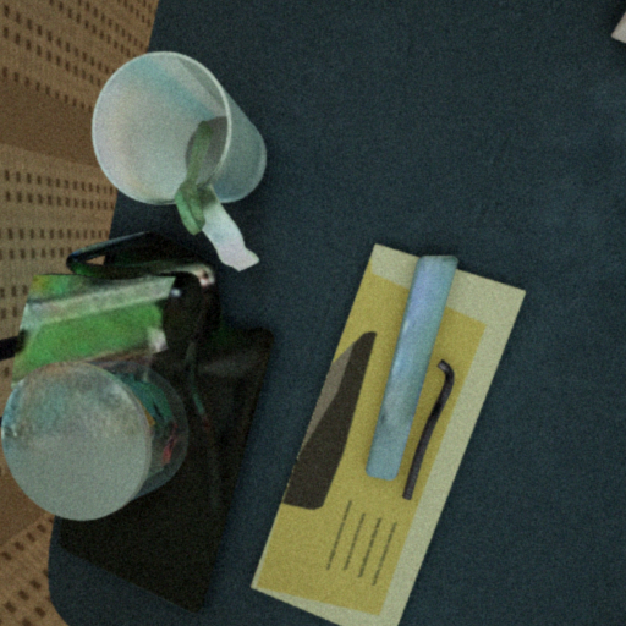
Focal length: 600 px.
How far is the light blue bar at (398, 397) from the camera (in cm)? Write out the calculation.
Physical span ≈ 14.7 cm
Edges: (375, 477), (439, 255)
Apparent span = √((439 − 375)² + (477 − 255)²) = 231 px
Depth = focal length × physical span / apparent span = 600 × 14.7 / 231 = 38.2 cm
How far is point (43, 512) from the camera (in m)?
0.66
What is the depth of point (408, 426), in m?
0.38
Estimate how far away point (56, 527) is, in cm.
46.8
